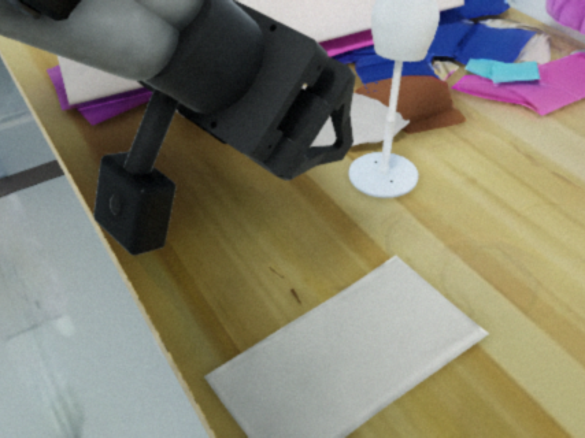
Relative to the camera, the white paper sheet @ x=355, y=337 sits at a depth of 45.4 cm.
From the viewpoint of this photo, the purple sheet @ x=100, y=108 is 66.8 cm away.
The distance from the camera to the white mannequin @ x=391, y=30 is 46.5 cm.
